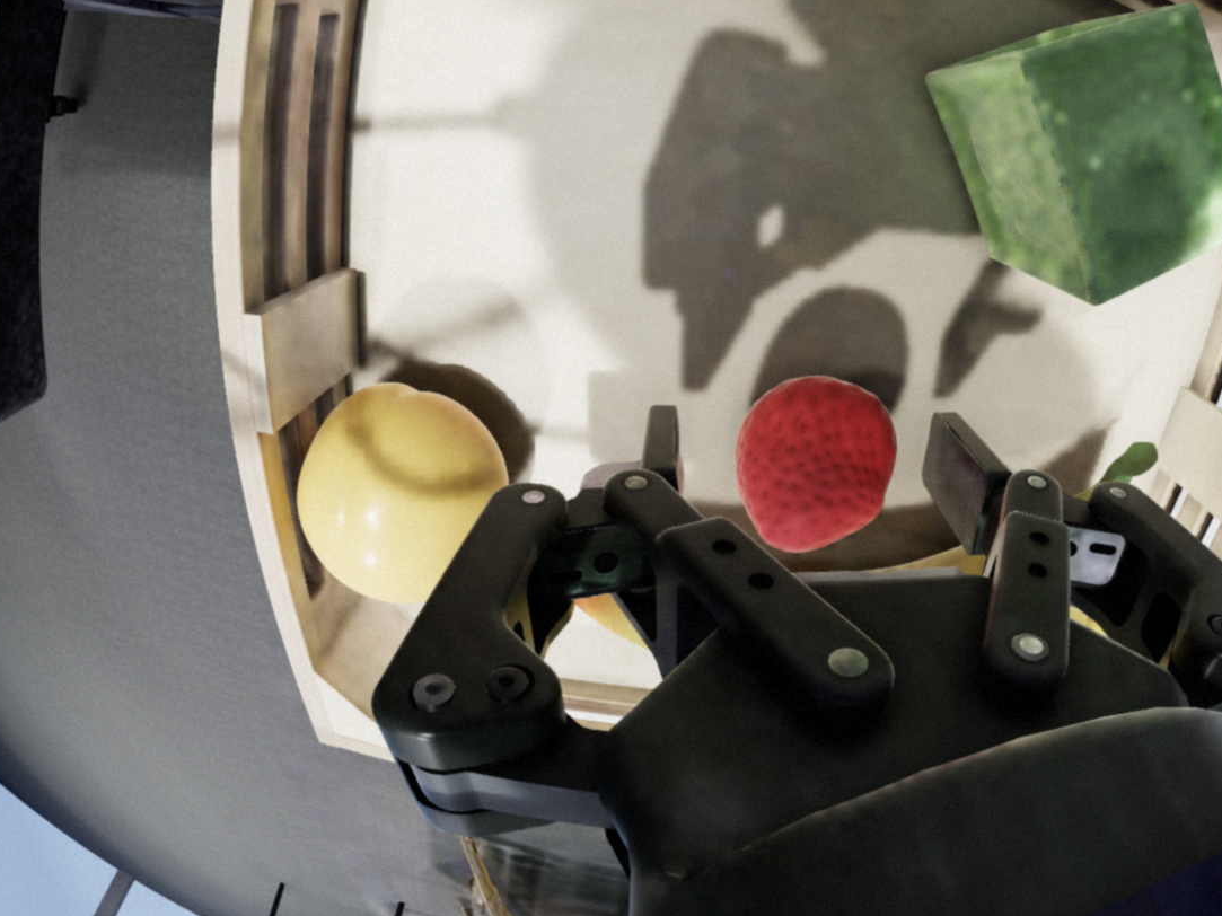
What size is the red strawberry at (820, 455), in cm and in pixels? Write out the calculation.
Actual size ~ 4.2 cm
Edge pixels: (740, 496), (891, 420)
Size in pixels = sqrt((891 - 740)**2 + (496 - 420)**2) = 169 px
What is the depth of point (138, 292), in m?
0.903
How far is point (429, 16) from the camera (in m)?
0.140
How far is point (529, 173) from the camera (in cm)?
15.8
